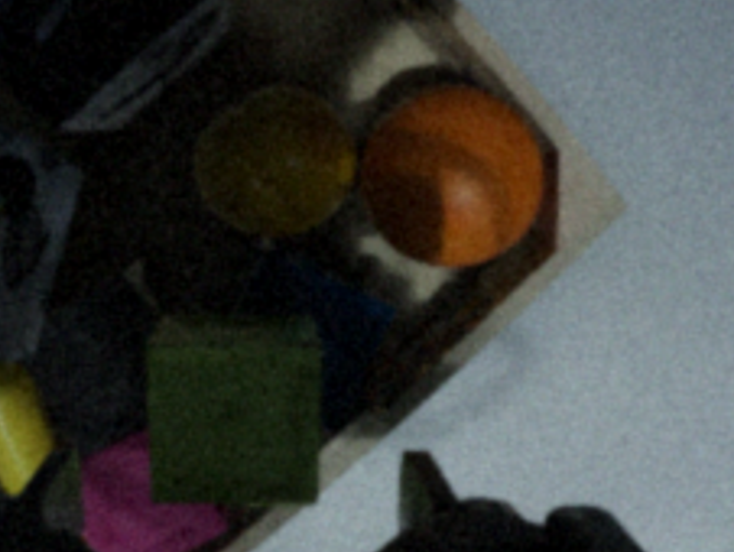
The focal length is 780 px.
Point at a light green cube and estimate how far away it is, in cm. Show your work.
Position in the image: (235, 436)
Edges: (146, 410), (320, 410)
Size in the image = 320 - 146 = 174 px
Actual size: about 5.4 cm
Distance from the camera = focal length * actual size / size in the image = 780 * 5.4 / 174 = 24.2 cm
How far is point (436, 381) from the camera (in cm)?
30.0
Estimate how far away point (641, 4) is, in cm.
32.3
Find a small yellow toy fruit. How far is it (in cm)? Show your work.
Position in the image: (254, 183)
Edges: (205, 199), (346, 128)
Size in the image = sqrt((346 - 205)^2 + (199 - 128)^2) = 158 px
Actual size: about 6.0 cm
Distance from the camera = focal length * actual size / size in the image = 780 * 6.0 / 158 = 29.6 cm
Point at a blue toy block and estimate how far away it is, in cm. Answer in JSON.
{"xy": [271, 280], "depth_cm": 29.1}
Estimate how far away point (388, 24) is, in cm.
32.0
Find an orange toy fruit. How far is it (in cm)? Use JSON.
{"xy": [430, 147], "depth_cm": 27.0}
